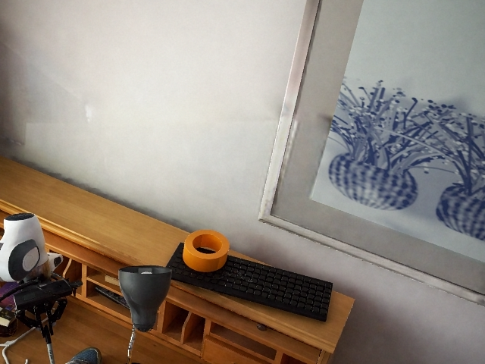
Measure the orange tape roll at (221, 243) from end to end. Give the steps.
Physical span ≈ 11.4 cm
Edge pixels: (184, 247), (227, 254)
Span in pixels = √((227 - 184)² + (254 - 247)²) = 44 px
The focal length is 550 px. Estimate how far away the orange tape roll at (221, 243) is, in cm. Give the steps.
Depth = focal length · physical span / span in pixels = 550 · 11.4 / 44 = 142.5 cm
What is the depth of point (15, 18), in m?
1.607
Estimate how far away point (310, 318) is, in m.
1.374
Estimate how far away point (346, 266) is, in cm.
148.1
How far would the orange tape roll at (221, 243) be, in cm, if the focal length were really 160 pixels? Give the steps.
Depth = focal length · physical span / span in pixels = 160 · 11.4 / 44 = 41.5 cm
